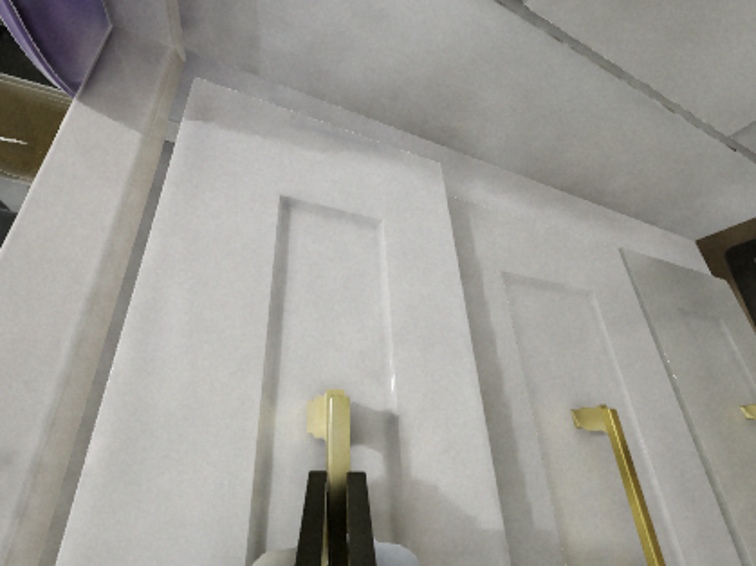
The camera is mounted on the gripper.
Does the purple slab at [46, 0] appear on the left or right relative to the tool tip? Left
Does the TCP fall short of the purple slab after 70 millimetres along its heading? Yes
